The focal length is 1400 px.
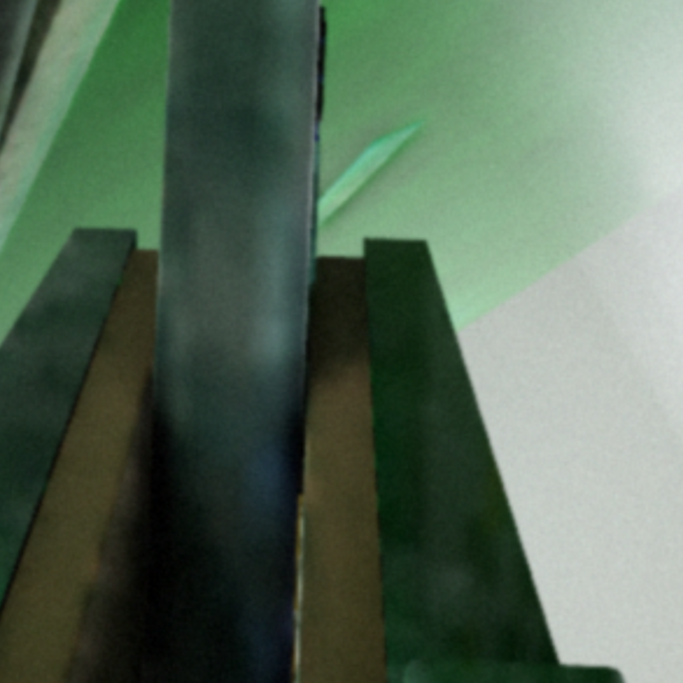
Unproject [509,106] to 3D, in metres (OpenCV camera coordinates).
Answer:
(0.140, -0.197, 1.197)

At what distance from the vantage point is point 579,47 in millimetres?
1122

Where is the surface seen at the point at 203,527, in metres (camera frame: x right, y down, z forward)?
(-0.007, 0.009, 0.066)

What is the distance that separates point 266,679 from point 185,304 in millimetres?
18

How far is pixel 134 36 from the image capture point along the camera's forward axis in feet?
1.966

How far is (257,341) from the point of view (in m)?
0.067

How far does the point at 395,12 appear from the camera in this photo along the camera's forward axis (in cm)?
77.1

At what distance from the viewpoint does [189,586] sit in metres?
0.066

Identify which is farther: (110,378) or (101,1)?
(101,1)

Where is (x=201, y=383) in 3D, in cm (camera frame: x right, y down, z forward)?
(-0.7, 0.2, 6.6)

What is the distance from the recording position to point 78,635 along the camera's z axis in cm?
4.9

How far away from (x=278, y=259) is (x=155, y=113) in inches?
26.02

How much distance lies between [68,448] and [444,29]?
0.821 m

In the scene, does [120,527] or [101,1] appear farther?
[101,1]

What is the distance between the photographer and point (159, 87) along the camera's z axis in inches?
26.72

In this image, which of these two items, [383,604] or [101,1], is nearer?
[383,604]

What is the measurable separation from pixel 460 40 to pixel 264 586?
86.4 centimetres

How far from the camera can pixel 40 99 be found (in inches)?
23.29

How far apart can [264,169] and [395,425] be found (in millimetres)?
14

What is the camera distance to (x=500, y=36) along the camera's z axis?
94.7cm
